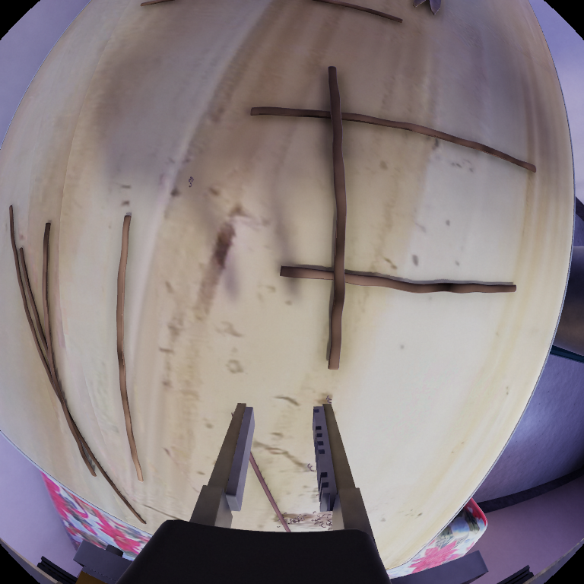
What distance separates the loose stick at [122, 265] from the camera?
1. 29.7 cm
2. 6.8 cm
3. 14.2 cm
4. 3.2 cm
3
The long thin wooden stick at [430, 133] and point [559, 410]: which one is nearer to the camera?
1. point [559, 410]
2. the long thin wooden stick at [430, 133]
2
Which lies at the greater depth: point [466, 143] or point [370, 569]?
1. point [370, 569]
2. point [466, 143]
2
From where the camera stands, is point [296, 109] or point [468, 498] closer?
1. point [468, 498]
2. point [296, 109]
2
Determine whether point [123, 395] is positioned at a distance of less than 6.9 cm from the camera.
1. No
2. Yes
1
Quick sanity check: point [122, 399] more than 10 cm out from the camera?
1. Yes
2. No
1
